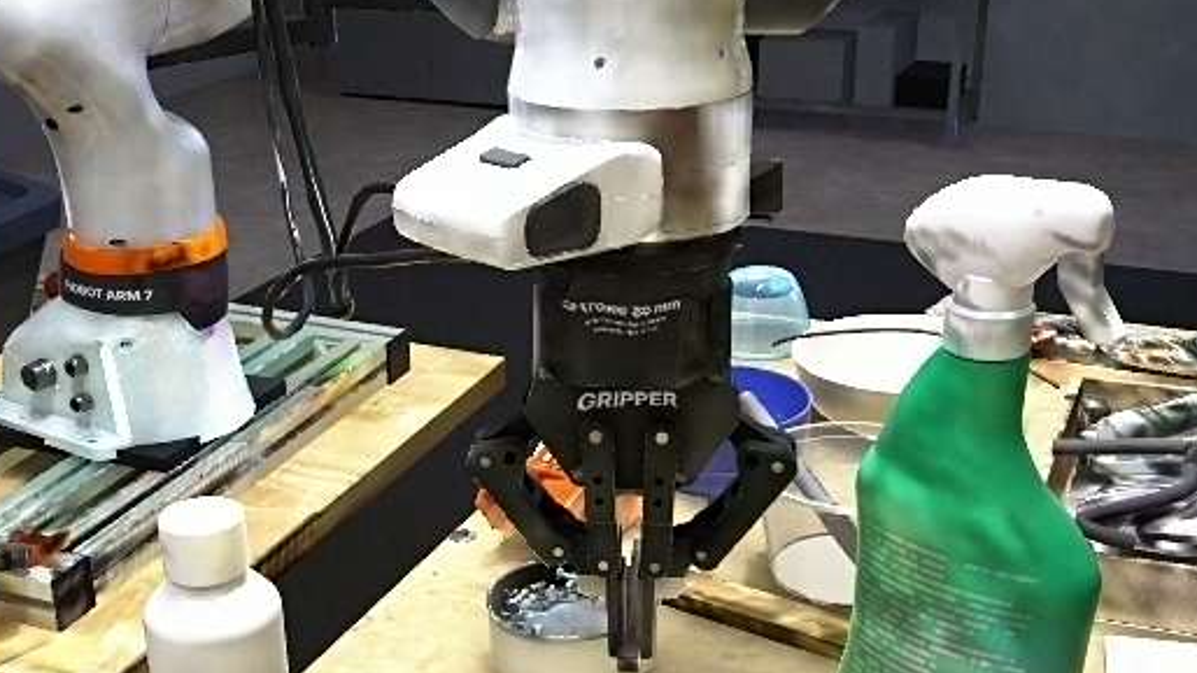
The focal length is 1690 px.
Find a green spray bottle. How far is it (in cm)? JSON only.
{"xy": [993, 608], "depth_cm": 67.8}
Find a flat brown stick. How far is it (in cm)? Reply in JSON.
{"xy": [765, 620], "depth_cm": 85.4}
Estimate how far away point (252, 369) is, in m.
1.446
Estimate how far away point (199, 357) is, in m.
1.283
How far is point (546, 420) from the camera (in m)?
0.652
